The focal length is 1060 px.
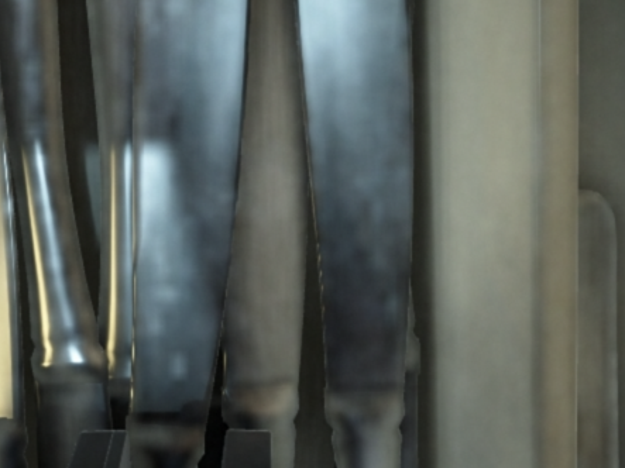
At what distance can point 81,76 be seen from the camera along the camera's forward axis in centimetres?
16.7

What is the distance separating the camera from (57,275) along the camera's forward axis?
161 millimetres

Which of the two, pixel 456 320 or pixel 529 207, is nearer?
pixel 529 207

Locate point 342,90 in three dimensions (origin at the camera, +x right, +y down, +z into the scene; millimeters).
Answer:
(4, -21, 160)

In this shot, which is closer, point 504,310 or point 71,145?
point 504,310

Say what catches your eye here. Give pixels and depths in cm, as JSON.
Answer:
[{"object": "knife", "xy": [346, 9], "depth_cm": 15.8}]

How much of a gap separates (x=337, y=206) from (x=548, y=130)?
0.132ft

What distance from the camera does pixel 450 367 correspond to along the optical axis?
0.168 meters

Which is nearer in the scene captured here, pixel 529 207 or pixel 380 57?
pixel 529 207

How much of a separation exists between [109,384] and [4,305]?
2.1 centimetres

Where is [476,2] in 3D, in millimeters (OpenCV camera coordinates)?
(22, -31, 147)

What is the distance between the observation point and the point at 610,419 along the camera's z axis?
177mm

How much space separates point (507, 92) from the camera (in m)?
0.139

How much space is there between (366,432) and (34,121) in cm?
7.0

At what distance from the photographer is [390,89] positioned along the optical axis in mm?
160

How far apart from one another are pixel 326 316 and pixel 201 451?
0.095 feet

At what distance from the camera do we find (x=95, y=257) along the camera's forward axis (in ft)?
0.561

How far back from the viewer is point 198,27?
0.154 m
